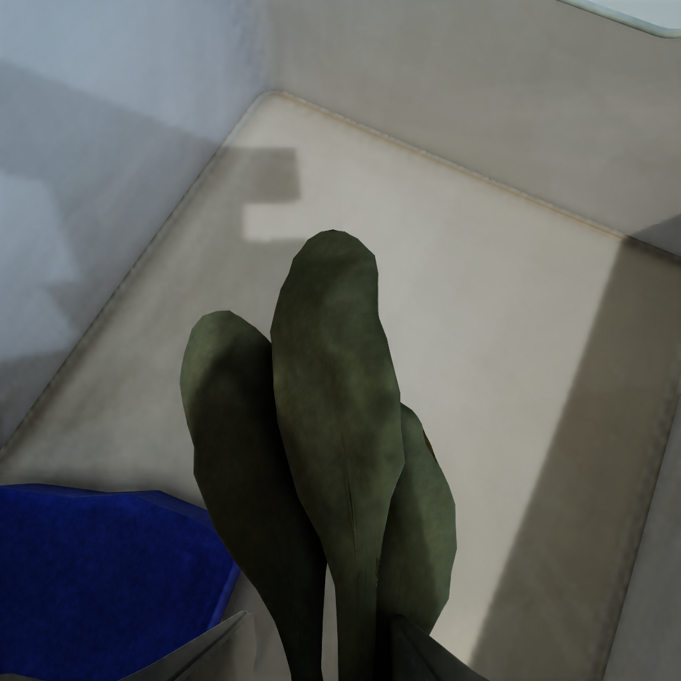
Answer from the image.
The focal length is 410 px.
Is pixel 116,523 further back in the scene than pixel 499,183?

No.

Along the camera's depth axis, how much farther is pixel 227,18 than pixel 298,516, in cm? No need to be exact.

11

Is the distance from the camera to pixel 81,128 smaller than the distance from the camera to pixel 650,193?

Yes.

